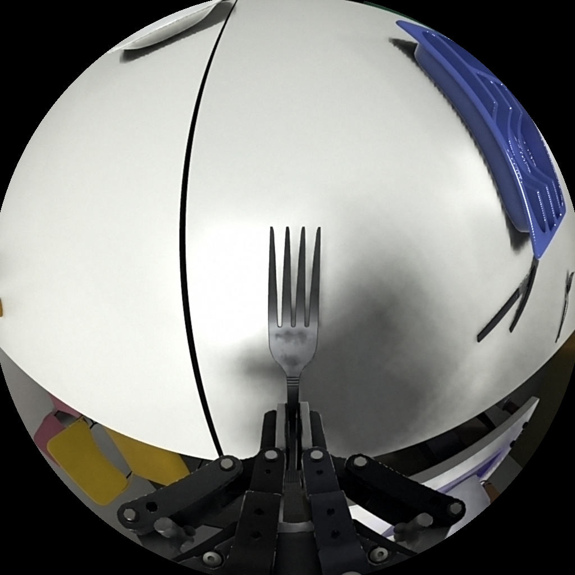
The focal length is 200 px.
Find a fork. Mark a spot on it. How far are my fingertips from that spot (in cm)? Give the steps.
Where the fingertips would meet: pixel (292, 413), depth ≈ 11.0 cm
Fork: pixel (287, 348), depth ≈ 10.1 cm
Ahead = object depth − fingertip depth = 10.1 − 11.0 = -0.9 cm
Right of the fingertips ≈ -0.3 cm
Down from the fingertips ≈ -4.6 cm
Straight-line distance = √(ahead² + right² + down²) = √((-0.9)² + (-0.3)² + (-4.6)²) = 4.7 cm
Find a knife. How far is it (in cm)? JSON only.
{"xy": [512, 301], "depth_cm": 14.4}
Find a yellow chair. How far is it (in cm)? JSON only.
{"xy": [142, 462], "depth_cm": 52.9}
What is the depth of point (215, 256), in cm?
13.9
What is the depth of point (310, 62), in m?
0.12
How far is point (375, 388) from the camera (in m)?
0.15
